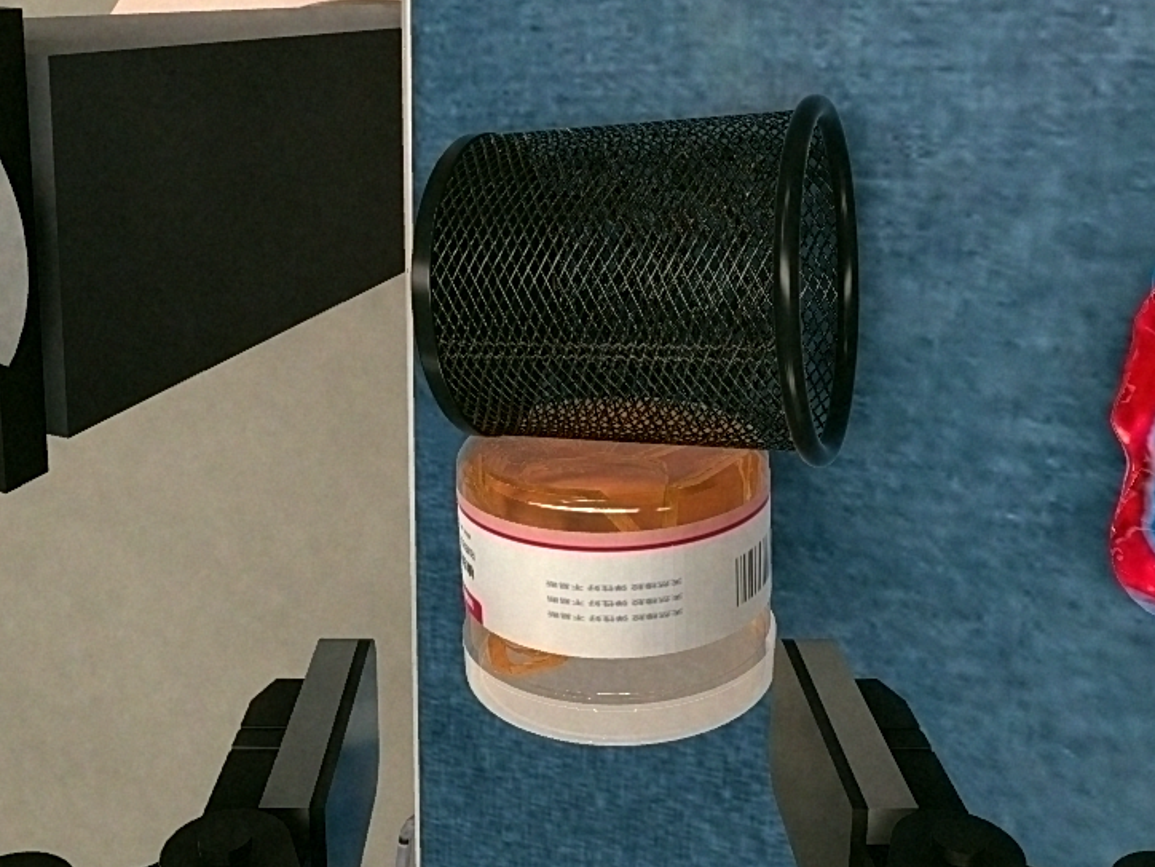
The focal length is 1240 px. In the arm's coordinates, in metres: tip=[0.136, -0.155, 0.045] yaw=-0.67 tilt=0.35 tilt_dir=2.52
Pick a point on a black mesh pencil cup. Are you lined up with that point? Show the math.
Black mesh pencil cup: pixel (496, 352)
Where the gripper would land: (755, 400)
Offset right in the picture ≈ -0.076 m
Offset up in the picture ≈ -0.007 m (as if seen from straight overhead; perspective puts the point's pixel above the landing spot)
Picture right, in the arm's axes = (cos(yaw), sin(yaw)) = (cos(-0.67), sin(-0.67)) = (0.784, -0.621)
Picture up, in the arm's axes = (-sin(yaw), cos(yaw)) = (0.621, 0.784)
Move = offset right × picture right + offset up × picture up = -0.076 × (0.784, -0.621) + (-0.007) × (0.621, 0.784) = (-0.064, 0.042) m
Target = tip + move = (0.136, -0.155) + (-0.064, 0.042) = (0.072, -0.113) m
Length of the move = √((-0.064)² + 0.042²) = 0.077 m
Lined up (within 0.02 m)? 0.077 ≥ 0.02, so no
